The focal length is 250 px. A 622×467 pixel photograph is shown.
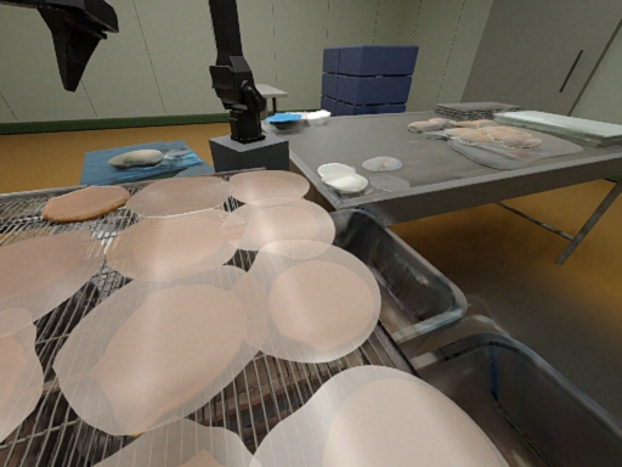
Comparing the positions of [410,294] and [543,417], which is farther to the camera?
[410,294]

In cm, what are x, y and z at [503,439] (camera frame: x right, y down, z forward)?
(29.3, 31.3, 37.9)

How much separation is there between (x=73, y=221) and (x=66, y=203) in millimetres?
48

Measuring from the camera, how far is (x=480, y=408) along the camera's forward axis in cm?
40.6

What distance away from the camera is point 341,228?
65.4 centimetres

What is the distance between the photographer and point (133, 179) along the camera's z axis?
1419mm

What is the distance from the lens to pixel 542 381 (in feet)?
1.076

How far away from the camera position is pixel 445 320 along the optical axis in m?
0.380

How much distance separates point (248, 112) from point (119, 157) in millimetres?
1334

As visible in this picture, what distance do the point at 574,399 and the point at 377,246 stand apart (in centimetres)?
38.3

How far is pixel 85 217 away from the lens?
0.298m

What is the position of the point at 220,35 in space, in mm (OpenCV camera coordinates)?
(-172, -376, 475)

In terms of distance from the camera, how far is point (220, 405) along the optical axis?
0.929 feet

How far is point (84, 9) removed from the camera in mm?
251

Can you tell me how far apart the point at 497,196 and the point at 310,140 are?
0.830m

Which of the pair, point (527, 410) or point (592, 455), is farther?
point (527, 410)

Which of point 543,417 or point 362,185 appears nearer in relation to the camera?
point 543,417
